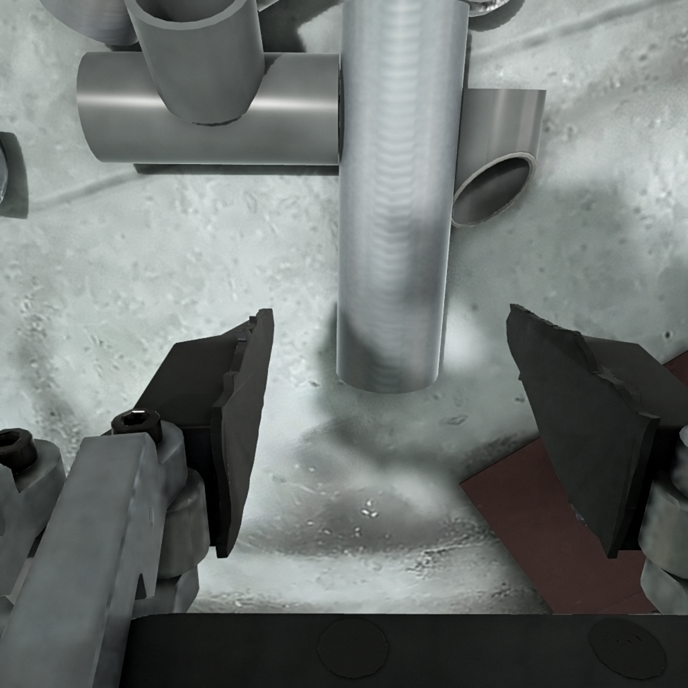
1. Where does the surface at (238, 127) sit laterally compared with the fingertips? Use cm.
left: 3.6 centimetres
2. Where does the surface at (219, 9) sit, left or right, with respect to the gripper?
left
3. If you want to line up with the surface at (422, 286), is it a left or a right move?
right
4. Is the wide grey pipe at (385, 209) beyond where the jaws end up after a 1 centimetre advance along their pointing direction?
yes
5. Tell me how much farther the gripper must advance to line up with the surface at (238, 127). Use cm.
around 2.9 centimetres
